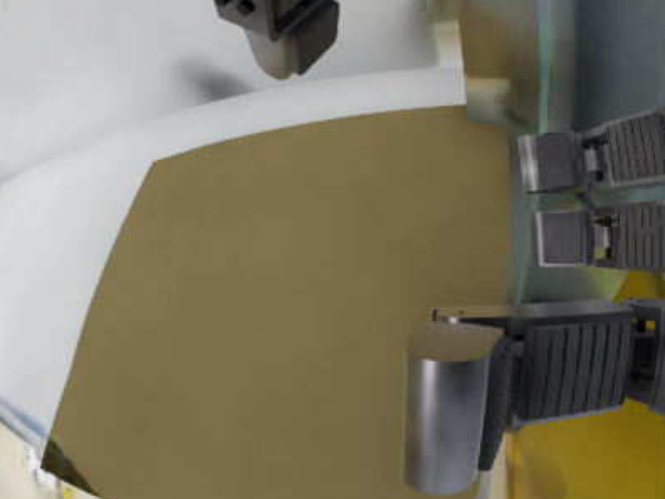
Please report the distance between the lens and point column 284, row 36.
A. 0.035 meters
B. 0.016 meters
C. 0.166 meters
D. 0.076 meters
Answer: D
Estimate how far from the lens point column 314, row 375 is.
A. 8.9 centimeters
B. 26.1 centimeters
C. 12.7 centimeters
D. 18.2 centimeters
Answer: C
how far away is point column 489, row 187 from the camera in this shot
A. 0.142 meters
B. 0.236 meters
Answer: A
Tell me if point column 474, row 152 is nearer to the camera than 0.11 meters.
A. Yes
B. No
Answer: B
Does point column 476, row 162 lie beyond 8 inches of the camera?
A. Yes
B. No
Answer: B
